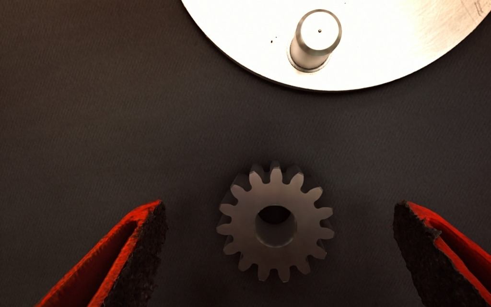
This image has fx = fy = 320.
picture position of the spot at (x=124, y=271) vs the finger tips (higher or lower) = lower
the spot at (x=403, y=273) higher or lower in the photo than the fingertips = lower
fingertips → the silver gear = 0.6in
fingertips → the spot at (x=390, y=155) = 2.5in
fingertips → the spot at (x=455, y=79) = 3.7in
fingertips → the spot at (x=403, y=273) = 3.0in
